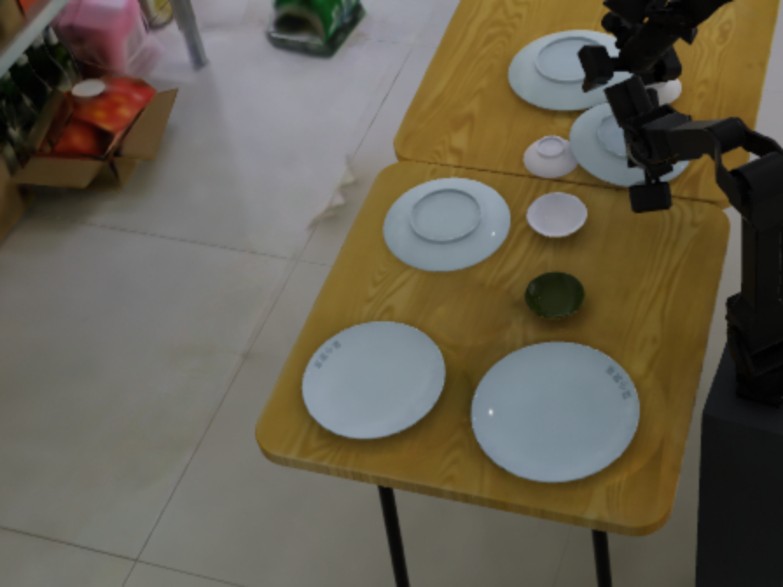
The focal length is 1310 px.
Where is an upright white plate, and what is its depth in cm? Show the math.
Location: (355, 399)
Edge pixels: (302, 379), (443, 379)
Size in the image = 443 − 302 = 141 px
True size ≈ 20.5 cm
Distance from the camera = focal length × true size ÷ size in the image = 1310 × 20.5 ÷ 141 = 190.5 cm
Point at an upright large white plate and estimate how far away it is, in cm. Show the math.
Location: (560, 390)
Edge pixels: (470, 412), (639, 412)
Size in the image = 639 − 470 = 169 px
True size ≈ 23.4 cm
Distance from the camera = focal length × true size ÷ size in the image = 1310 × 23.4 ÷ 169 = 181.4 cm
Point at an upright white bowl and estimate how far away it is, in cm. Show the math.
Location: (572, 210)
Edge pixels: (526, 214), (587, 214)
Size in the image = 587 − 526 = 61 px
True size ≈ 9.7 cm
Distance from the camera = focal length × true size ÷ size in the image = 1310 × 9.7 ÷ 61 = 208.3 cm
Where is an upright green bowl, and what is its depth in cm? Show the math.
Location: (546, 296)
Edge pixels: (524, 296), (585, 296)
Size in the image = 585 − 524 = 61 px
True size ≈ 9.0 cm
Distance from the camera = focal length × true size ÷ size in the image = 1310 × 9.0 ÷ 61 = 193.3 cm
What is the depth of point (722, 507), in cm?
195.5
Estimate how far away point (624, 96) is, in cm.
186.7
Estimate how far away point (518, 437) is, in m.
1.79
